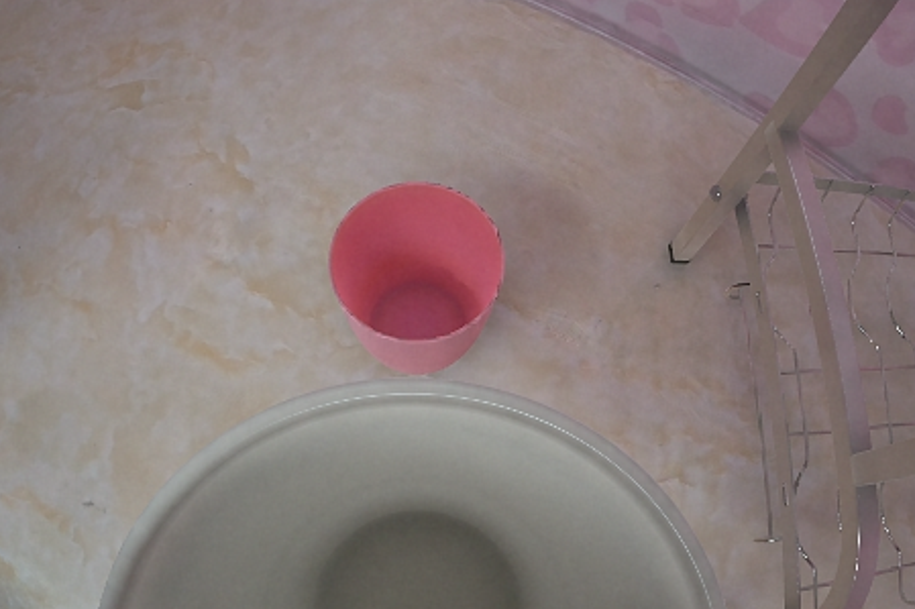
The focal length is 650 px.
The real-world width of the pink cup @ 418,241 is close to 8.0 cm.
